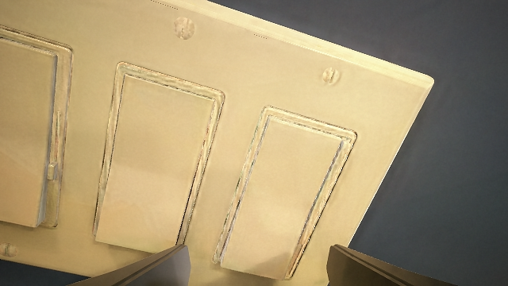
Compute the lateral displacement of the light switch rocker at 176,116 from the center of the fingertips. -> Left: 2.6cm.
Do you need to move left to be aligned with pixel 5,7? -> Yep.
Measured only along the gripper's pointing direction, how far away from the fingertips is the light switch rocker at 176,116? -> About 2.2cm.
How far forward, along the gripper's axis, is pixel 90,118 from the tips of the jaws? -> About 2.3cm.
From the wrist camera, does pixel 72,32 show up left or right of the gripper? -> Left.
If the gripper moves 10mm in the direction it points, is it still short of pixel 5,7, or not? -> Yep.
